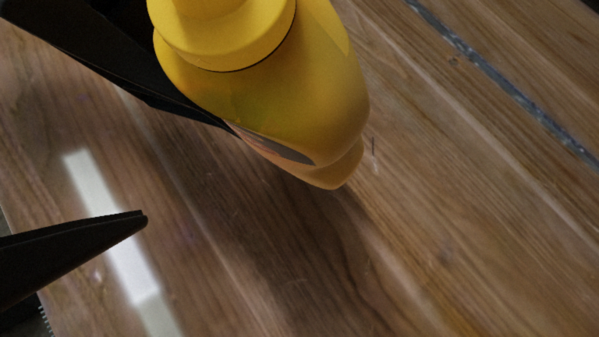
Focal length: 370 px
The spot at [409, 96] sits 38 centimeters from the camera.
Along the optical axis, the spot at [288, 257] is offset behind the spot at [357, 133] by 14 centimeters.
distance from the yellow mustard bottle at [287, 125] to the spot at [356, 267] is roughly 19 centimeters
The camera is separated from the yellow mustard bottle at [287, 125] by 12 centimeters.
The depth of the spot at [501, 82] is 42 centimeters.
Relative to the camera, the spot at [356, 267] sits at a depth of 28 centimeters.
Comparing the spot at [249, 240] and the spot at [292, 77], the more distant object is the spot at [249, 240].
